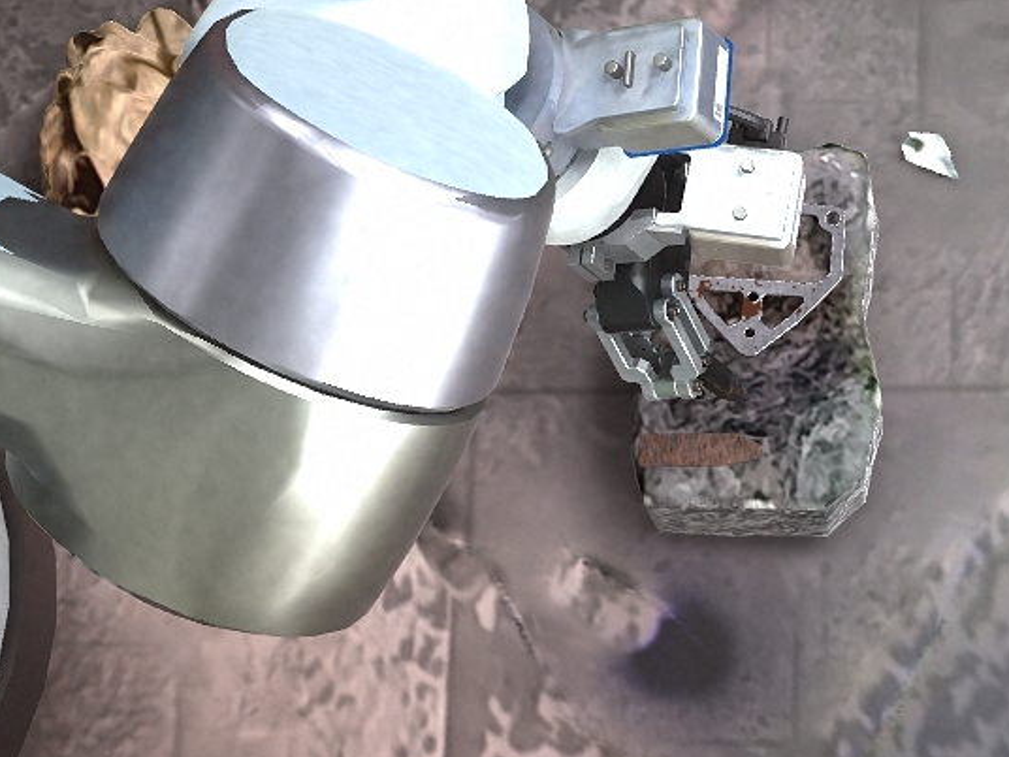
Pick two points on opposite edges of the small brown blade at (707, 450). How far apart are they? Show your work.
Actual size ~ 5.4 cm
Endpoints: (640, 450), (762, 450)
Size in the image = 762 - 640 = 122 px
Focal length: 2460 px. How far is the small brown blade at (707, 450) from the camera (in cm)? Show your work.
Depth = focal length * actual size / size in the image = 2460 * 5.4 / 122 = 108.9 cm
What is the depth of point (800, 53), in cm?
121.9
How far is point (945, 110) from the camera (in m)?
1.199
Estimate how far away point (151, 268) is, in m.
0.488
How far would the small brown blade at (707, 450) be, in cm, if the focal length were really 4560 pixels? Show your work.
Depth = focal length * actual size / size in the image = 4560 * 5.4 / 122 = 201.8 cm
